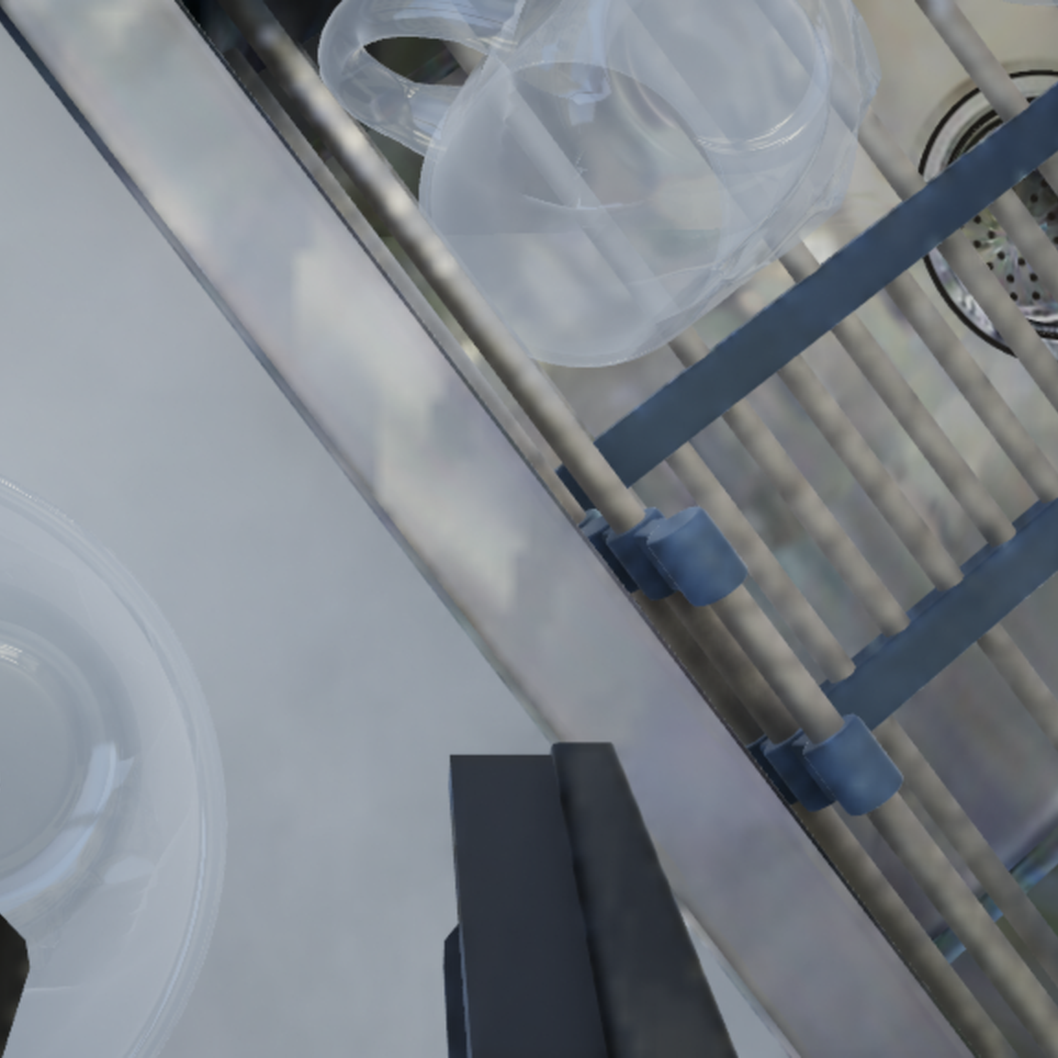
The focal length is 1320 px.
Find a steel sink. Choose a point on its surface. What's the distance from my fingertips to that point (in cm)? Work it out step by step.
Where the fingertips would meet: pixel (229, 866), depth ≈ 10.2 cm
Steel sink: pixel (276, 206), depth ≈ 22.0 cm
Ahead = object depth − fingertip depth = 22.0 − 10.2 = 11.8 cm
Right of the fingertips ≈ -0.6 cm
Down from the fingertips ≈ -8.0 cm
Distance = √(ahead² + right² + down²) = √(11.8² + (-0.6)² + (-8.0)²) = 14.3 cm
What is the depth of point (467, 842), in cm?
8.8
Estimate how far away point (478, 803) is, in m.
0.09
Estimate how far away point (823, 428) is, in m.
0.32
